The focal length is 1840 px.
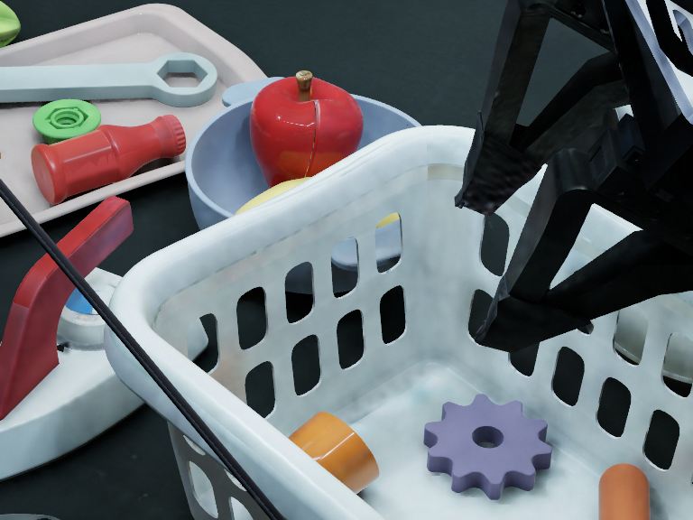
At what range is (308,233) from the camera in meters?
0.733

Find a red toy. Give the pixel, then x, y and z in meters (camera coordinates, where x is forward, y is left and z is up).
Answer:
[61,162], at (0.891, 0.138, 0.047)

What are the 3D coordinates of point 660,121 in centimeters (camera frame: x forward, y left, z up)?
(49.3, -8.4, 3.7)

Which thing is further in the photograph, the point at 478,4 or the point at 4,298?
the point at 478,4

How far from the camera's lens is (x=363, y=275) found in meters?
0.770

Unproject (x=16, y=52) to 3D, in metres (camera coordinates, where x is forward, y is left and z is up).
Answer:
(0.999, 0.179, 0.113)

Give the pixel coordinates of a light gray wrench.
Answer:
(107, 87)

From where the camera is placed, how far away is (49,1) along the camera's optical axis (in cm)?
106.4

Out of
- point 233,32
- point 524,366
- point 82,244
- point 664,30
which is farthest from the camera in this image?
point 233,32

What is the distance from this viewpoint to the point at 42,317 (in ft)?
2.479

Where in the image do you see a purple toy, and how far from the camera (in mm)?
[465,429], 768 mm

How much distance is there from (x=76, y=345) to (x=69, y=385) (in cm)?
2.6

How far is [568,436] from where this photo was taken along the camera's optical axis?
2.538 ft

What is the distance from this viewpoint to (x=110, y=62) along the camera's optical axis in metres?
1.009

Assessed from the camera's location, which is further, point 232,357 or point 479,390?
point 479,390

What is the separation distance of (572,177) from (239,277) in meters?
0.238

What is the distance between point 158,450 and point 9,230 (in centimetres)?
15.8

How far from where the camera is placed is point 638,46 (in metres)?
0.523

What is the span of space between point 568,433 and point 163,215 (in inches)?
9.67

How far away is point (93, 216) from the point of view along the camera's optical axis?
78.1 centimetres
